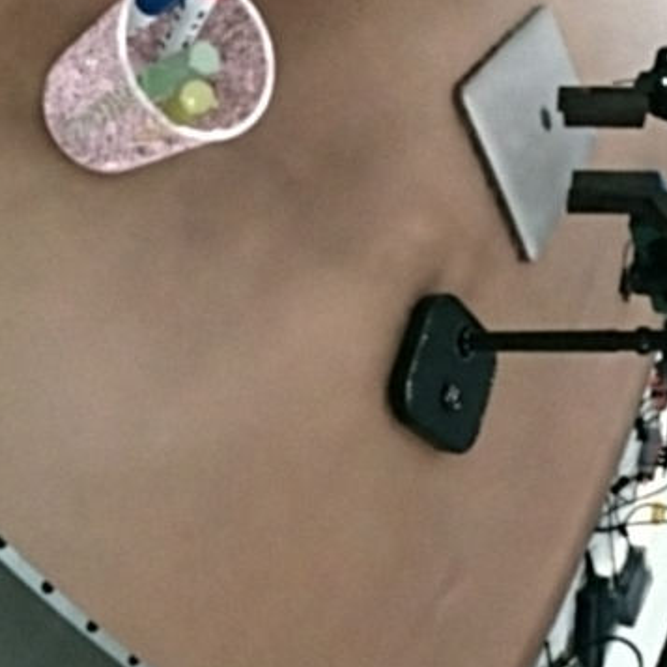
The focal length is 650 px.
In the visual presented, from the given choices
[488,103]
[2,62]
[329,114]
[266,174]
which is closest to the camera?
[2,62]

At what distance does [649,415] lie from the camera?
1.072 m

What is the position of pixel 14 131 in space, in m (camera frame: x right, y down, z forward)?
(-0.169, -0.107, 0.305)

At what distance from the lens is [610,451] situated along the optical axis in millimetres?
916

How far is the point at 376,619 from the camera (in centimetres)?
51.9

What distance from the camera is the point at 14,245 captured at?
0.309 m

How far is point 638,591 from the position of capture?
3.246ft

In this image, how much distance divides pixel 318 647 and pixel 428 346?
25.9 centimetres

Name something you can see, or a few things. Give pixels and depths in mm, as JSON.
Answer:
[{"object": "pink pen holder", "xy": [193, 135], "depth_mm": 276}, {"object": "grey laptop", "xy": [524, 137], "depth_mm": 674}, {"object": "black stand", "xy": [451, 350], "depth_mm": 559}]

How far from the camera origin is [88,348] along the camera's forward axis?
341 mm

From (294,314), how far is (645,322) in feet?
2.688

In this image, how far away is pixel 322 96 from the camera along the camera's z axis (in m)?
0.472

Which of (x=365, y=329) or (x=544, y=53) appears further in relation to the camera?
(x=544, y=53)

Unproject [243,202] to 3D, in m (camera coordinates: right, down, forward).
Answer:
(-0.059, -0.086, 0.420)

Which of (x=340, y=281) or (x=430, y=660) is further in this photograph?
(x=430, y=660)

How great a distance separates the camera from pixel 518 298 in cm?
69.0

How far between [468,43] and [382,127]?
19.5 centimetres

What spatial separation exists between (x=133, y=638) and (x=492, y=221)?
1.668 ft
